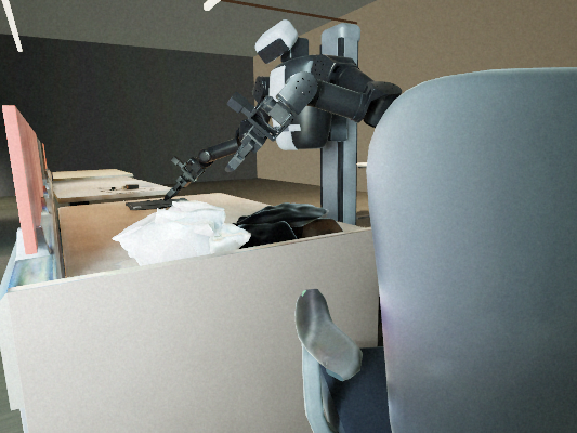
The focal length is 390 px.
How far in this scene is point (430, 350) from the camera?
46.6cm

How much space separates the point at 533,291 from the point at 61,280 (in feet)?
2.334

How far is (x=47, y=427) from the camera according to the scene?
67.5 centimetres

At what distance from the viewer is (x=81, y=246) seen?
1.177 m

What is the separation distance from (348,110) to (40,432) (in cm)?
100.2

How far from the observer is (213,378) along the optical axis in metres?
0.845

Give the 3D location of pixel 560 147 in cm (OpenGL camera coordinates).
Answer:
(28.8, 7.3, -42.6)

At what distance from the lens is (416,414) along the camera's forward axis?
51.0 cm

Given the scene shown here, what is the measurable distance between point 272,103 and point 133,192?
172.5cm

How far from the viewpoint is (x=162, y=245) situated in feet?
2.680

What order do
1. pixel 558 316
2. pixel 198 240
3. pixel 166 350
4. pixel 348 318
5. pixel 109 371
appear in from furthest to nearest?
pixel 348 318 > pixel 198 240 > pixel 166 350 > pixel 109 371 > pixel 558 316

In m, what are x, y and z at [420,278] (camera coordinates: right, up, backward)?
(0.150, -0.071, -0.449)

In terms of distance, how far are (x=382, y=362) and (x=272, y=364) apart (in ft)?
0.837

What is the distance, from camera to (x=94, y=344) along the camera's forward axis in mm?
699

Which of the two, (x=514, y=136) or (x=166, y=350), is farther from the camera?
(x=166, y=350)

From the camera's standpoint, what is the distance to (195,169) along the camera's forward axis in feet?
6.792

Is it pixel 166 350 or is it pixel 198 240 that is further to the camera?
pixel 198 240

